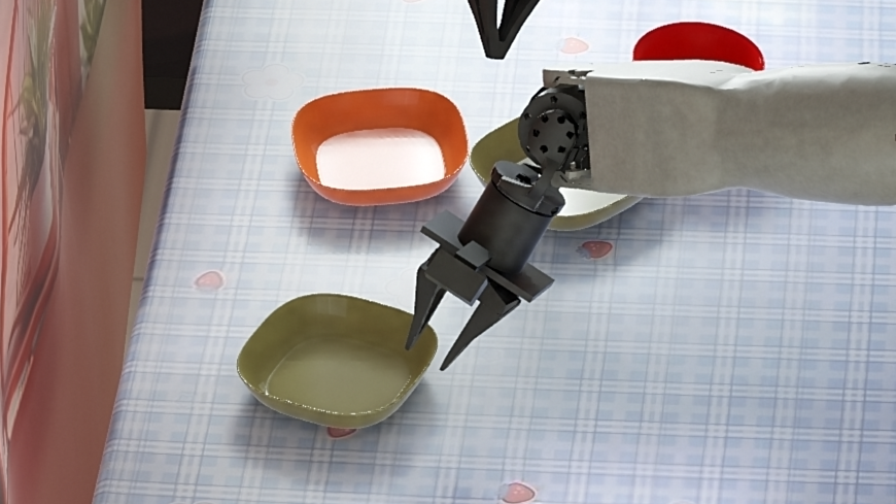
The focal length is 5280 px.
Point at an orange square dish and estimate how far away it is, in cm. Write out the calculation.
Position in the image: (350, 156)
Edge pixels: (294, 154), (468, 138)
Span in the image = √((468 − 294)² + (154 − 138)²) = 175 px
True span ≈ 14.6 cm
Distance from the camera = focal length × true span / span in the image = 5280 × 14.6 / 175 = 440.5 cm
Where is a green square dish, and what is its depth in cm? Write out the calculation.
Position in the image: (306, 350)
Edge pixels: (252, 334), (417, 384)
Span in the image = √((417 − 252)² + (384 − 334)²) = 172 px
True span ≈ 13.8 cm
Distance from the camera = focal length × true span / span in the image = 5280 × 13.8 / 172 = 423.6 cm
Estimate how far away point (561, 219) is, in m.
4.31
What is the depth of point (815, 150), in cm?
386.0
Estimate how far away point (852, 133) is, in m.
3.84
